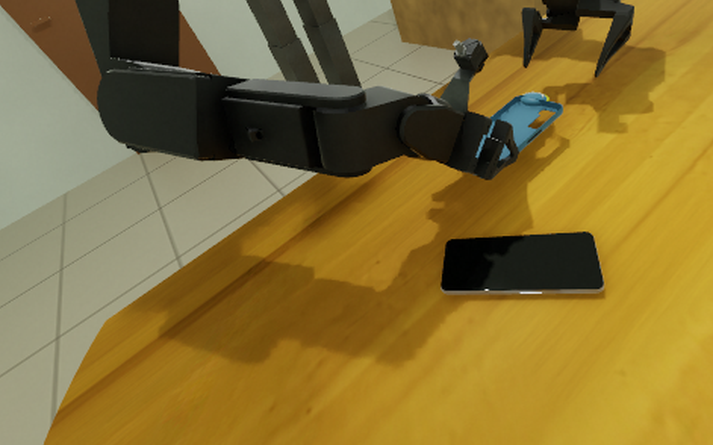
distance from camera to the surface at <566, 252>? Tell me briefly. 0.383 meters.
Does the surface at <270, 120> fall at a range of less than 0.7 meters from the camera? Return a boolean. True
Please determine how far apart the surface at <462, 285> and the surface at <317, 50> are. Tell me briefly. Roughly 0.702 meters in a straight line.
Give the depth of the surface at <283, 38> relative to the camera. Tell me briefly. 0.788 meters from the camera.
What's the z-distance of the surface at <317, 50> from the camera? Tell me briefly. About 0.890 meters from the camera.
